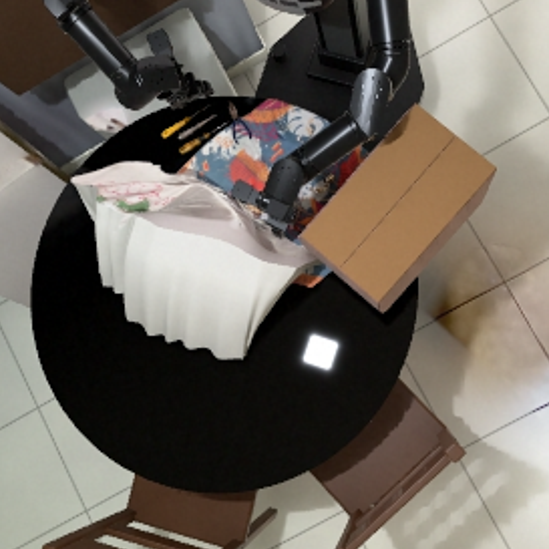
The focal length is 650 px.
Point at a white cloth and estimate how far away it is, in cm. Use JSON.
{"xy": [208, 268], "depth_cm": 163.4}
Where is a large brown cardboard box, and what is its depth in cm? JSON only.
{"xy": [437, 167], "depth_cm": 146.3}
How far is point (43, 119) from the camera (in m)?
2.37
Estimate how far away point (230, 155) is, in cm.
185.1
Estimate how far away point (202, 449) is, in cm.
180.4
